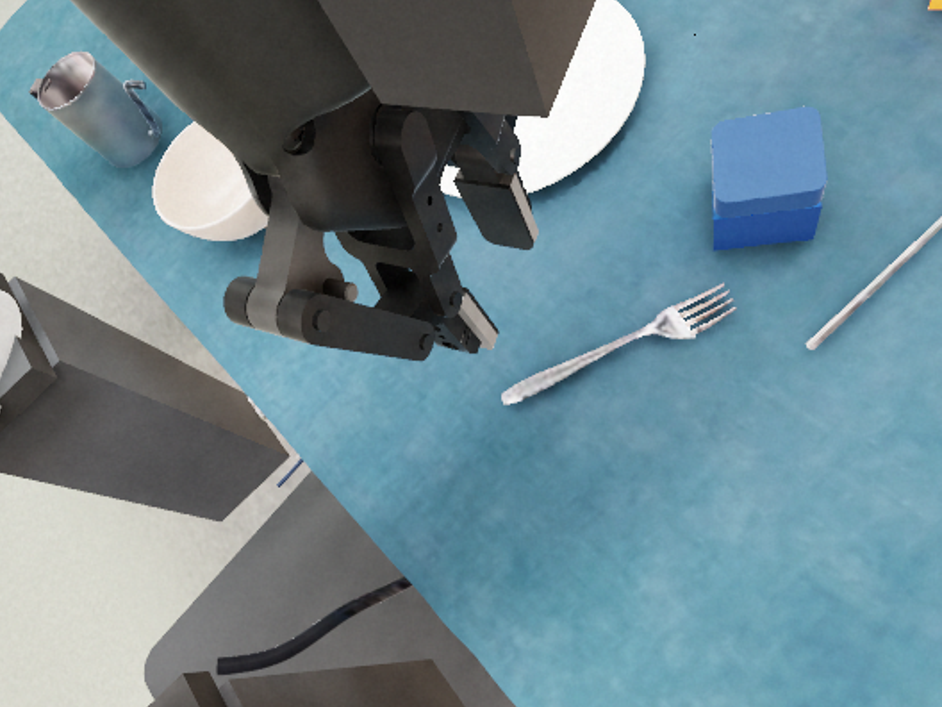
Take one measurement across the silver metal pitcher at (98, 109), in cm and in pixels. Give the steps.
True size ≈ 6.6 cm
Opposite edges: (77, 135), (122, 82)
Apparent size = sqrt((122 - 77)^2 + (135 - 82)^2) = 70 px
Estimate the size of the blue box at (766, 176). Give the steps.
True size ≈ 7.8 cm
Opposite edges: (759, 114), (774, 242)
Apparent size = sqrt((774 - 759)^2 + (242 - 114)^2) = 129 px
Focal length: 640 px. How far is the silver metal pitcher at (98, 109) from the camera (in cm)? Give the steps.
Distance = focal length * true size / apparent size = 640 * 6.6 / 70 = 60.3 cm
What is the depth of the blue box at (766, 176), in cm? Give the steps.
Distance = focal length * true size / apparent size = 640 * 7.8 / 129 = 38.7 cm
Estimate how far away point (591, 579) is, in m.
0.393
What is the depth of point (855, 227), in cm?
40.8
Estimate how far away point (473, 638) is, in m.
0.404
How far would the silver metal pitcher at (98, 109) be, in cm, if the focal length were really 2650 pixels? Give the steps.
Distance = focal length * true size / apparent size = 2650 * 6.6 / 70 = 249.9 cm
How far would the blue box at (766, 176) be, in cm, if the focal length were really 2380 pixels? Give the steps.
Distance = focal length * true size / apparent size = 2380 * 7.8 / 129 = 143.9 cm
